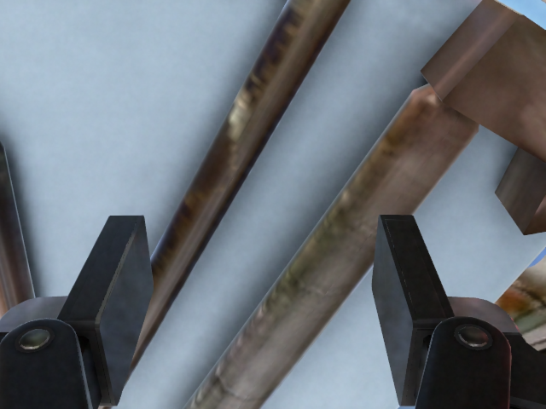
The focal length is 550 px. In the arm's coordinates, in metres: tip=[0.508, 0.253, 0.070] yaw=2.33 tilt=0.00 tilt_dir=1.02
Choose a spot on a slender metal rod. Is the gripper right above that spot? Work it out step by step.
Slender metal rod: pixel (243, 146)
Going straight down, the gripper lands at: (264, 157)
Gap right in the picture ~ -0.006 m
Gap up in the picture ~ 0.010 m
Picture right, in the arm's axes = (cos(yaw), sin(yaw)) = (cos(2.33), sin(2.33)) = (-0.688, 0.725)
Picture up, in the arm's axes = (-sin(yaw), cos(yaw)) = (-0.725, -0.688)
Move = gap right * picture right + gap up * picture up = -0.006 * (-0.688, 0.725) + 0.010 * (-0.725, -0.688) = (-0.003, -0.011) m
Goal = tip + move = (0.508, 0.253) + (-0.003, -0.011) = (0.505, 0.242) m
Length of the move = sqrt((-0.003)**2 + (-0.011)**2) = 0.011 m
Lined up (within 0.02 m)? 0.011 < 0.02, so yes
